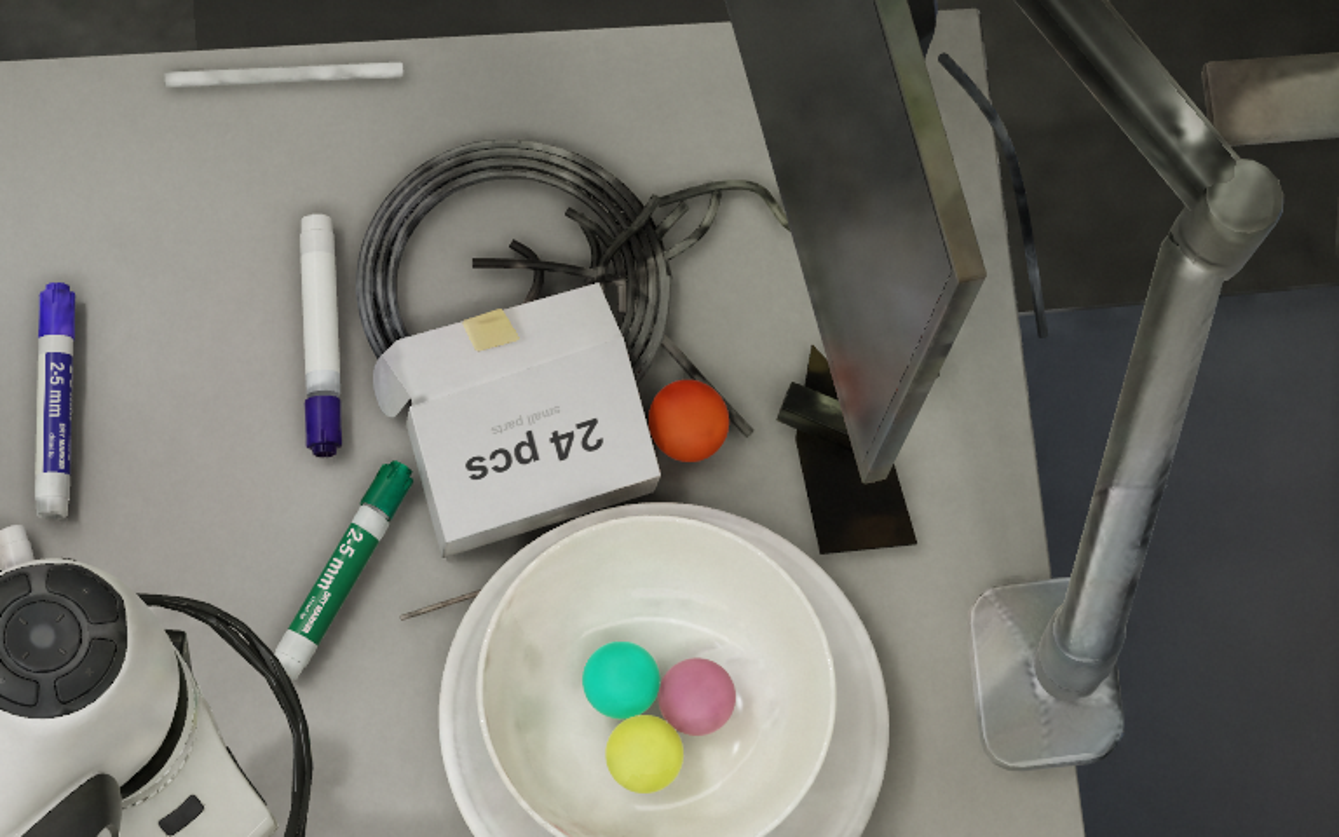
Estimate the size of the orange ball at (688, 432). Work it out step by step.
True size ≈ 4.3 cm
Edge pixels: (688, 380), (688, 462)
Apparent size = 462 − 380 = 82 px
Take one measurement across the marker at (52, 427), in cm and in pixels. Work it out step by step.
True size ≈ 9.6 cm
Edge pixels: (51, 519), (55, 335)
Apparent size = √((55 − 51)² + (519 − 335)²) = 184 px
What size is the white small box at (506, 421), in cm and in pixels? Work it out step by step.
True size ≈ 12.0 cm
Edge pixels: (413, 451), (635, 381)
Apparent size = √((635 − 413)² + (451 − 381)²) = 233 px
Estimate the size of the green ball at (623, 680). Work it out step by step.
True size ≈ 3.9 cm
Edge pixels: (582, 680), (660, 680)
Apparent size = 660 − 582 = 78 px
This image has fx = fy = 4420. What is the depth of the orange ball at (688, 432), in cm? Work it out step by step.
Distance = focal length × true size ÷ apparent size = 4420 × 4.3 ÷ 82 = 231.8 cm
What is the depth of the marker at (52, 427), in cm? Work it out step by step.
Distance = focal length × true size ÷ apparent size = 4420 × 9.6 ÷ 184 = 230.6 cm
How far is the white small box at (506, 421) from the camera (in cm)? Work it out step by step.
Distance = focal length × true size ÷ apparent size = 4420 × 12.0 ÷ 233 = 227.6 cm
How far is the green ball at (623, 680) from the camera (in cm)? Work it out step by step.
Distance = focal length × true size ÷ apparent size = 4420 × 3.9 ÷ 78 = 221.0 cm
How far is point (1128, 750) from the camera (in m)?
2.57
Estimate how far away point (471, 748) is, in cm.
221.7
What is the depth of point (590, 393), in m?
2.26
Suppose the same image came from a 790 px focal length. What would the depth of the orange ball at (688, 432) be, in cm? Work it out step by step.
Distance = focal length × true size ÷ apparent size = 790 × 4.3 ÷ 82 = 41.4 cm
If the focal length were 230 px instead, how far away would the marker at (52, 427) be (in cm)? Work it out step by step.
Distance = focal length × true size ÷ apparent size = 230 × 9.6 ÷ 184 = 12.0 cm
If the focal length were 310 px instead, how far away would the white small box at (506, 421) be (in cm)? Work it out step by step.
Distance = focal length × true size ÷ apparent size = 310 × 12.0 ÷ 233 = 16.0 cm
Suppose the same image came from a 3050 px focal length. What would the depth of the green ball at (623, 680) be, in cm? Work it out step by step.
Distance = focal length × true size ÷ apparent size = 3050 × 3.9 ÷ 78 = 152.5 cm
